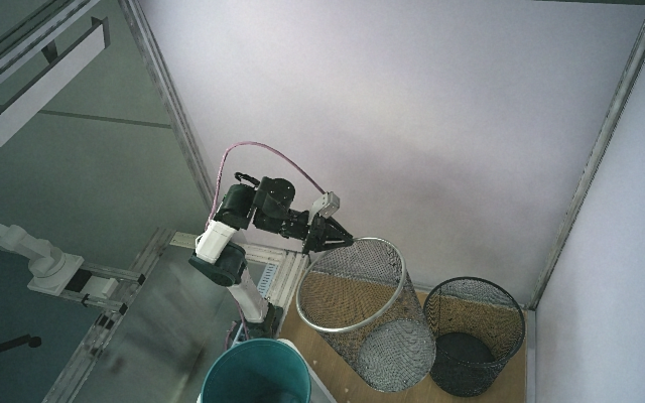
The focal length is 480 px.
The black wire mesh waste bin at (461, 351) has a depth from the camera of 137 cm.
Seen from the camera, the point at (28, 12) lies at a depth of 139 cm.
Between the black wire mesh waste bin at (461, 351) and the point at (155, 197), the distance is 128 cm.
